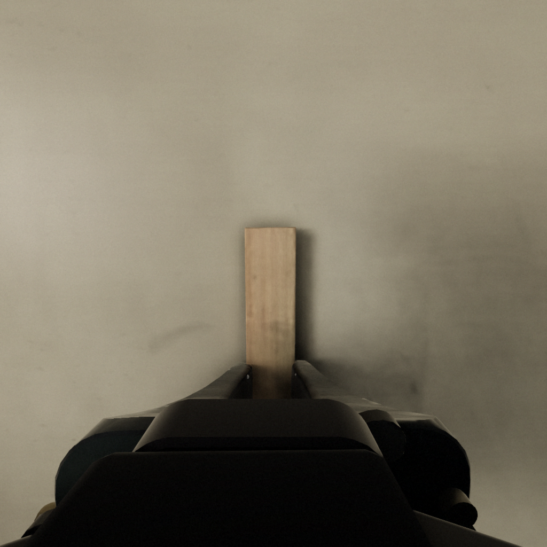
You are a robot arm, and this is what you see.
Measure the straight-line distance from the surface at (265, 98) to the surface at (63, 538). Use m. Roughly is fine. Answer: 0.12 m.
Looking at this photo, what's the depth of the surface at (346, 135)? Use m. Roughly is fine. Answer: 0.11 m.
Along the optical axis, what's the offset from the surface at (63, 538) to the surface at (276, 175)? Use m. Roughly is fine. Answer: 0.10 m.
What distance is the surface at (462, 152) from the camera at? Use m. Roughly is fine. Answer: 0.11 m.
Quick one: depth of the surface at (436, 394)? Use m. Roughly is fine. Answer: 0.12 m.
Distance of the surface at (265, 98) from the lens? Use m. Roughly is fine. Answer: 0.11 m.
If you measured straight from the surface at (346, 135) to the surface at (459, 119) with a ruler, what would you get? Use m. Roughly is fine. Answer: 0.04 m.
Find the distance between the surface at (459, 119) and the camera. Use m. Roughly is fine. Answer: 0.11 m.
